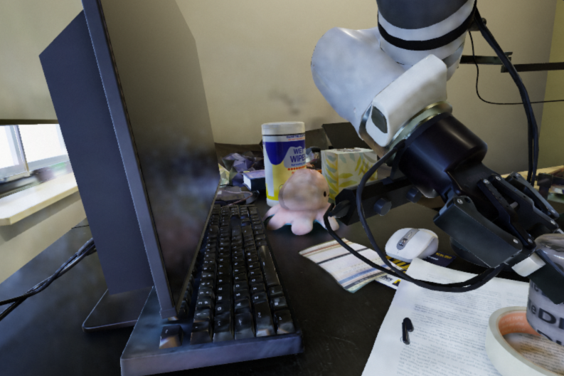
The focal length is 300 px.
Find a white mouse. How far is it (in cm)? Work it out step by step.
Location: (421, 244)
Endpoints: (386, 244), (438, 246)
Size in pixels = sqrt((438 - 386)**2 + (246 - 244)**2) = 52 px
True size ~ 8.1 cm
Distance from the camera = focal length * true size / size in pixels = 300 * 8.1 / 52 = 46.7 cm
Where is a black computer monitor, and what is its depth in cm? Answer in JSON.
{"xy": [162, 209], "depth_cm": 20.6}
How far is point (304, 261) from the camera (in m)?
0.469
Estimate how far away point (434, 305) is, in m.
0.341
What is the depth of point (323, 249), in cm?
50.5
